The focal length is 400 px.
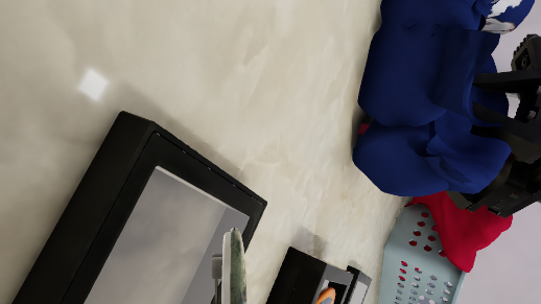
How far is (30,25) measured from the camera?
6.9cm

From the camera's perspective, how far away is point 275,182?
17.1 cm

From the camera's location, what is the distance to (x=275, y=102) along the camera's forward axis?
151 mm

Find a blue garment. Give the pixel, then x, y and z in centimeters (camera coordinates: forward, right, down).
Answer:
(422, 126), at (21.7, 8.2, -1.4)

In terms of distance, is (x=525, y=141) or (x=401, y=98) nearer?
(x=401, y=98)

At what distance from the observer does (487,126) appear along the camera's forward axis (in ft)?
0.848

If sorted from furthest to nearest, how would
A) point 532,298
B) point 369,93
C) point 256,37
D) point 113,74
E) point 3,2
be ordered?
point 532,298 > point 369,93 > point 256,37 > point 113,74 > point 3,2

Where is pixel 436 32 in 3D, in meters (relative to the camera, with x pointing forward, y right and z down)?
(0.200, 0.083, -0.060)

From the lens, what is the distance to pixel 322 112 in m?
0.193

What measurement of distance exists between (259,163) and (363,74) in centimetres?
10.6

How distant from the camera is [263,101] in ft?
0.473

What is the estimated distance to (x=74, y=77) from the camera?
3.11 inches

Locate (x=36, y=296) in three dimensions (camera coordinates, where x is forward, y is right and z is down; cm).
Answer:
(7.9, -4.7, 2.9)

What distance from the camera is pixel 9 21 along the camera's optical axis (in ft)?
0.216

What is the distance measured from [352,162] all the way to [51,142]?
0.676 feet

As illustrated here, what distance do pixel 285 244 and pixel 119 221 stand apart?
0.127 metres

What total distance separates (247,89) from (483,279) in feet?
2.657

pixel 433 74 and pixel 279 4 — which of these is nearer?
pixel 279 4
